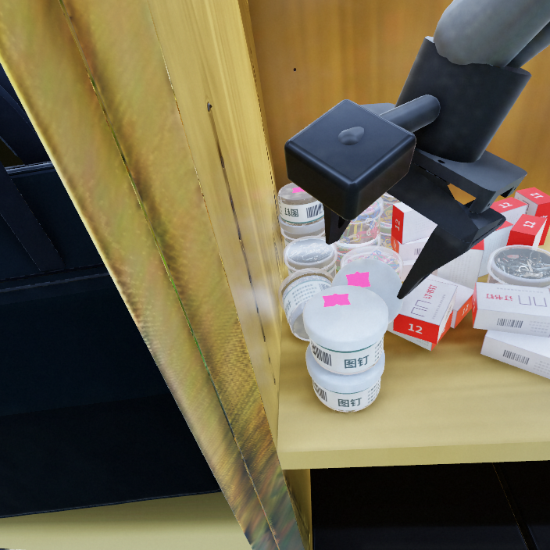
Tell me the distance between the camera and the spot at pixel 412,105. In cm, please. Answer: 18.1 centimetres.
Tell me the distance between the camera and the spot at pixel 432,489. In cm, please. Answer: 44.7 centimetres.
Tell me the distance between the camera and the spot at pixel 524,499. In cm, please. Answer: 42.4 centimetres.
